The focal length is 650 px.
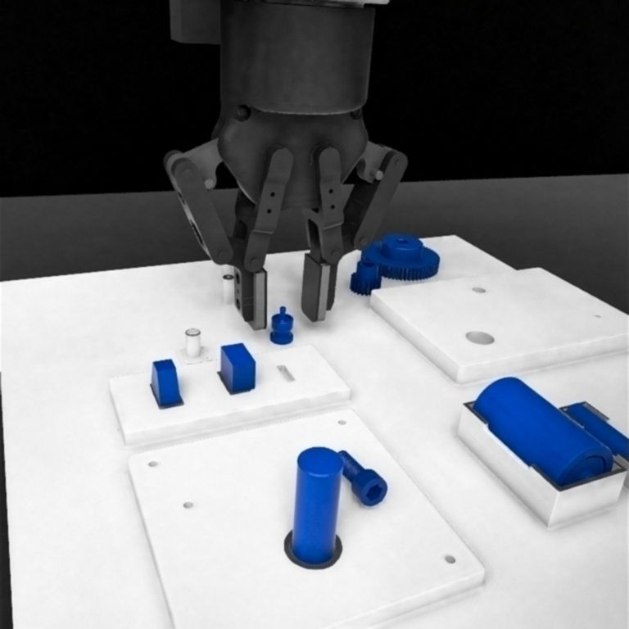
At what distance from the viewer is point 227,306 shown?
439 millimetres

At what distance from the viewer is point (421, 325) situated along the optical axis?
0.40m

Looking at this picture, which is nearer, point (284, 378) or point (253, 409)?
point (253, 409)

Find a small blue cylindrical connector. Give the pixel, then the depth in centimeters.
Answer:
(282, 324), 39.1 centimeters

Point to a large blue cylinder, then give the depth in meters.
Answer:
[510,407], 0.298 meters

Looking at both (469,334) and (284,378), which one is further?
(469,334)

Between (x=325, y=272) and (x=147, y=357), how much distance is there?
0.372 feet

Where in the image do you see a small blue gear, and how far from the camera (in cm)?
[364, 285], 46.5 cm

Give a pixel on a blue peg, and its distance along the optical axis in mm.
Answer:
(312, 470), 221 mm

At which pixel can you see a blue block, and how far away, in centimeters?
[160,386], 31.5 centimeters

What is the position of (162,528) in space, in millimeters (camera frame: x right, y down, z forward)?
(-57, 81, 247)

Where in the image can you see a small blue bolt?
[372, 495]

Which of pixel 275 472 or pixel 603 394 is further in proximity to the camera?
pixel 603 394

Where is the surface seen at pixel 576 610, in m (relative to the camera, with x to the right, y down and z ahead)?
(0.095, 0.107, 0.236)

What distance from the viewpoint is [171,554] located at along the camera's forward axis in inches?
9.29

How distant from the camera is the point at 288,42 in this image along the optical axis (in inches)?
11.46

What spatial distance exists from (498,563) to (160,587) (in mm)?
128

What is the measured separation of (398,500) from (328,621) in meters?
0.07

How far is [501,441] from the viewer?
297mm

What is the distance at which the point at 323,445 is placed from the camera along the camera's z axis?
29.8 centimetres

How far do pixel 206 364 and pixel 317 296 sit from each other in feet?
0.25

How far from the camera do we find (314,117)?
335 mm

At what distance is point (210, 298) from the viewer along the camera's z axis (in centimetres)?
44.8
